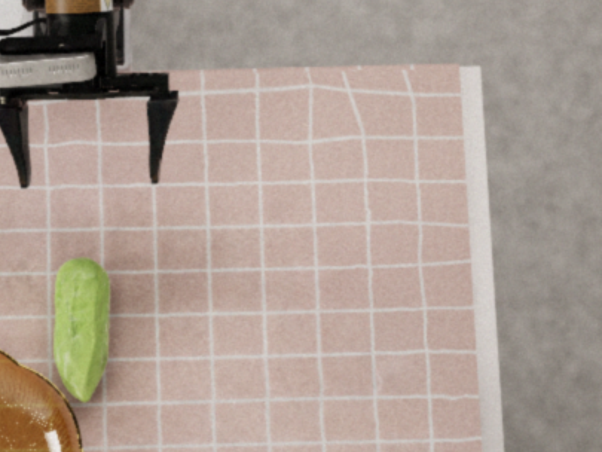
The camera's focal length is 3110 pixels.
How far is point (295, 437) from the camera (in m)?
2.701
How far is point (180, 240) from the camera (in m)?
2.749
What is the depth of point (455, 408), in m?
2.711
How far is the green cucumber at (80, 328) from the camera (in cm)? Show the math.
Physical size ≈ 12.5 cm
Endpoints: (79, 399), (83, 257)
Size in the image = √((83 − 79)² + (399 − 257)²) = 142 px
Depth = focal length × physical size ÷ size in the image = 3110 × 12.5 ÷ 142 = 273.8 cm
